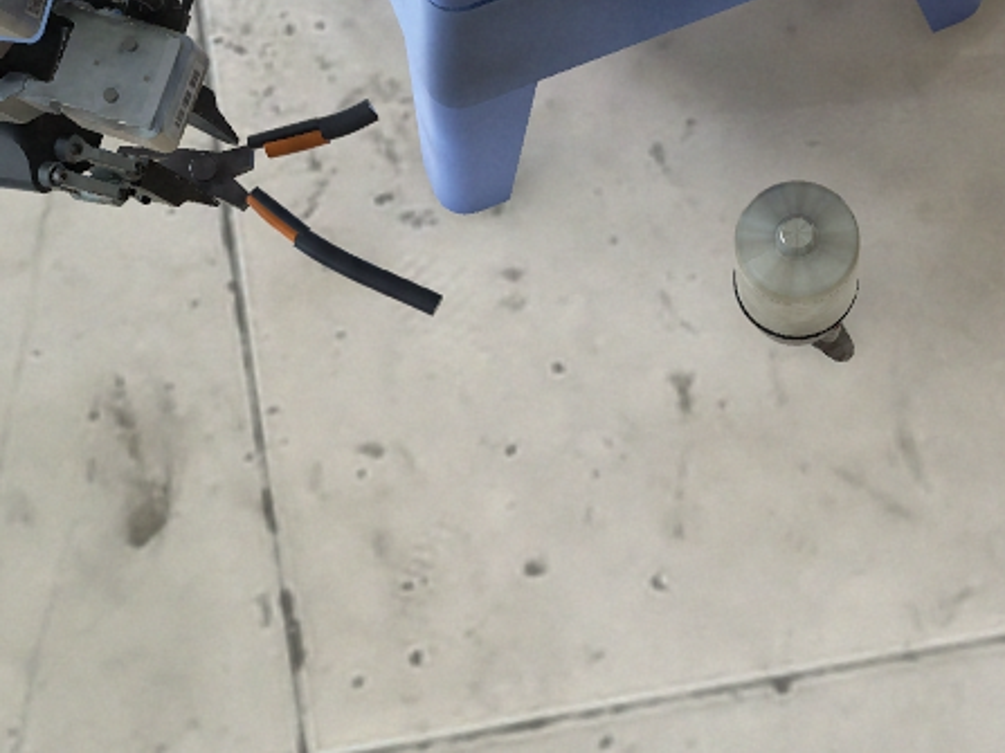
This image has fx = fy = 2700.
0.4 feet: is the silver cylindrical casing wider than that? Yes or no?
no

